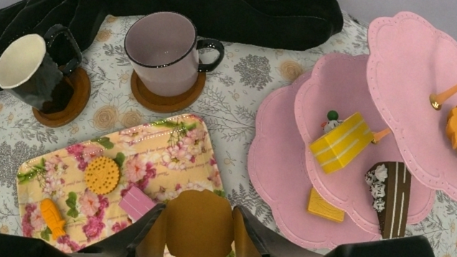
The round biscuit at (107, 171) right of the gripper?
No
Compute the distance from the fingertips to the brown coaster at (77, 107). (in metres)
0.311
How far are the fingers' ends from the yellow striped cake at (349, 136)? (in metres)
0.156
tool tip to the brown chocolate cake at (386, 190), distance please
(in metres)
0.178
